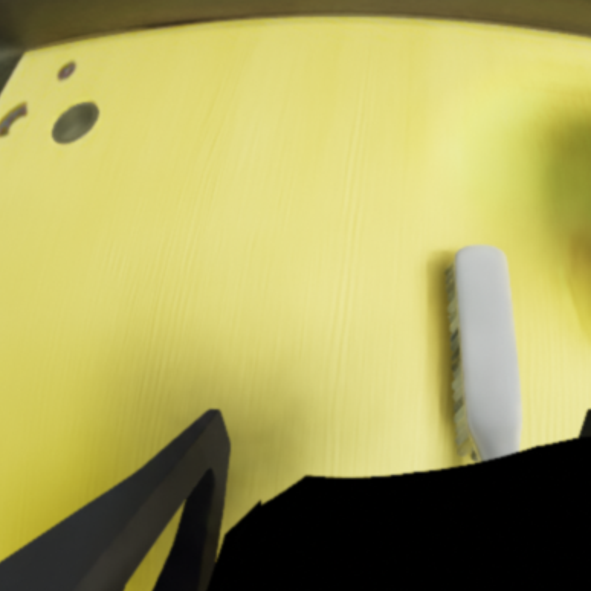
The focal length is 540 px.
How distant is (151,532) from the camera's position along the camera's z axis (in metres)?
0.09

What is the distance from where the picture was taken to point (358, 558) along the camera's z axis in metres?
0.02

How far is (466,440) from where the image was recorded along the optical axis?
0.32 m

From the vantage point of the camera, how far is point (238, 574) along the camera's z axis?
1.7cm

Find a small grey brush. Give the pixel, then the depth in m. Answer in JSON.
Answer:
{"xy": [500, 431], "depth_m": 0.282}

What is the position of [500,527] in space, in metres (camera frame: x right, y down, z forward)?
(0.007, 0.008, 0.017)

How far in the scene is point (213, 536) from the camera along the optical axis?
121mm

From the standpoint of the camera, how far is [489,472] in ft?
0.05

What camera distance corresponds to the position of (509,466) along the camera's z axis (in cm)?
1.6

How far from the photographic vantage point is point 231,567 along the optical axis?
16mm

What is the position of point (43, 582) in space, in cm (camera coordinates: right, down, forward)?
(-4.0, 4.1, 6.8)
